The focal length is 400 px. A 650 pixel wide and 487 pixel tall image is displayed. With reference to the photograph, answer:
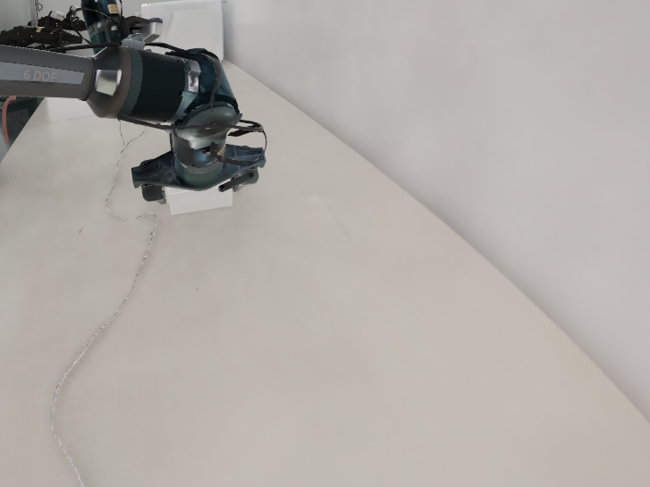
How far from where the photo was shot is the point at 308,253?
1.553 feet

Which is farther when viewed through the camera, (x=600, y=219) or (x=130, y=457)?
(x=600, y=219)

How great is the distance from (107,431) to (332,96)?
0.698m

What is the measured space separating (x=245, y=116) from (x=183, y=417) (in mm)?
723

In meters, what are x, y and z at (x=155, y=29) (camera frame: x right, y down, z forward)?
(-0.261, -0.338, 0.530)

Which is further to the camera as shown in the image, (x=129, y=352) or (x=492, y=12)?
(x=492, y=12)

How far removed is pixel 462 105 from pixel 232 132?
0.284 m

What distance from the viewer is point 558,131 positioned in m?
0.351

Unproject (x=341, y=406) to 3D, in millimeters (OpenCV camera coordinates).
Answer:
(16, 133, 311)

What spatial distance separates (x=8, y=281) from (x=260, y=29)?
3.181 ft

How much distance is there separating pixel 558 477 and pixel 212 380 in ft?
1.004

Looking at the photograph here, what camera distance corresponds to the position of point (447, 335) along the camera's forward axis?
38.2cm

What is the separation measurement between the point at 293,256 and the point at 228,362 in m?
0.165

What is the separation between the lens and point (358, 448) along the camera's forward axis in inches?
11.05

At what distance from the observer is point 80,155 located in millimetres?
664

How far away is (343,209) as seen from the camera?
22.06 inches

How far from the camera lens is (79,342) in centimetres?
32.7

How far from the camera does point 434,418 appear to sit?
0.305 meters

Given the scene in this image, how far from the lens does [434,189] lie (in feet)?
1.826

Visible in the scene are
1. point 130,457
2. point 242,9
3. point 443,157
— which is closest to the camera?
point 130,457

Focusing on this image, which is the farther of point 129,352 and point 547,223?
point 547,223

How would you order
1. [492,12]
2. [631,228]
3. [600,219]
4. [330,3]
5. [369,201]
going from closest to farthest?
1. [631,228]
2. [600,219]
3. [492,12]
4. [369,201]
5. [330,3]

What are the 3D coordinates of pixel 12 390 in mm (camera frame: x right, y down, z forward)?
(-276, 138, 267)
